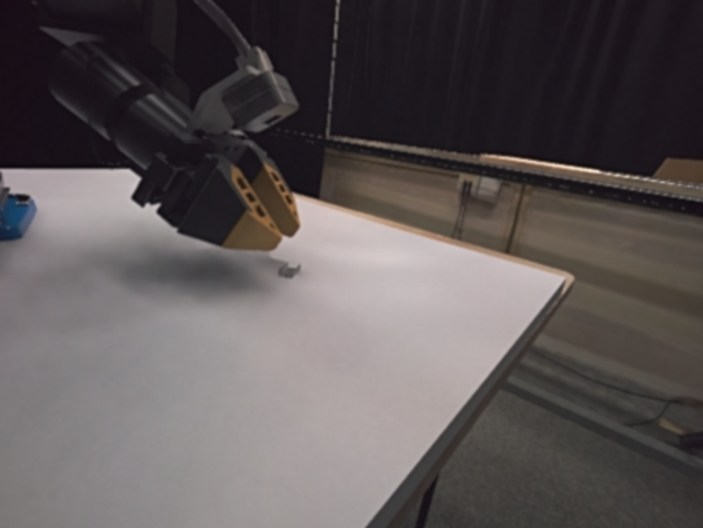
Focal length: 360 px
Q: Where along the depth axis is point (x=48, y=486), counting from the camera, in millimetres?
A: about 127mm
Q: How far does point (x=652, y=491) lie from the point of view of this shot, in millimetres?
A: about 878mm
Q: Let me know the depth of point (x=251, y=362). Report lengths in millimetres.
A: about 198mm
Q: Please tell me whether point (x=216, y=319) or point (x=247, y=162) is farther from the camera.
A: point (x=247, y=162)
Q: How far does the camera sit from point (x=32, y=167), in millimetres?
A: about 1401mm
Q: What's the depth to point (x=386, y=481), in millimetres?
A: about 134mm
